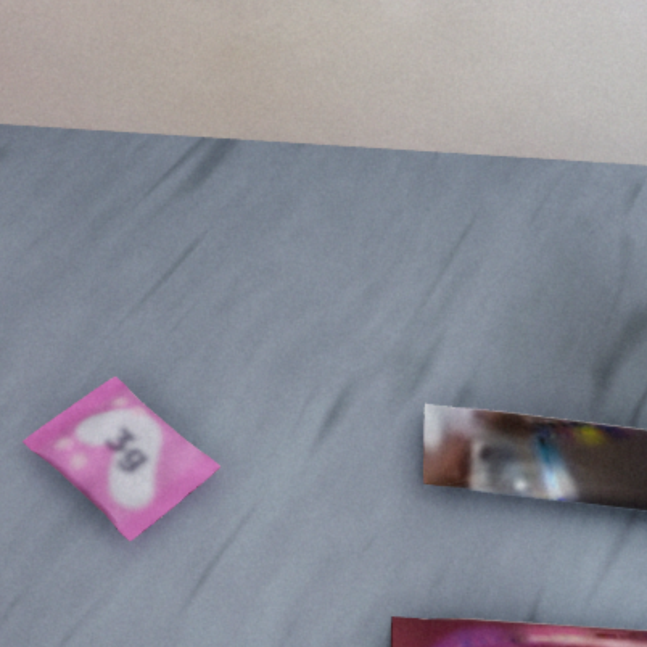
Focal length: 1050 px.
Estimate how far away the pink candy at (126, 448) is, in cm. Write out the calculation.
True size ≈ 2.4 cm
Edge pixels: (83, 494), (157, 416)
Size in the image = √((157 − 83)² + (494 − 416)²) = 108 px
Distance = focal length × true size ÷ size in the image = 1050 × 2.4 ÷ 108 = 23.3 cm
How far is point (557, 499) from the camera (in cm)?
23.8
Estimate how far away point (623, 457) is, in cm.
24.1
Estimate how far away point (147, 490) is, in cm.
22.3
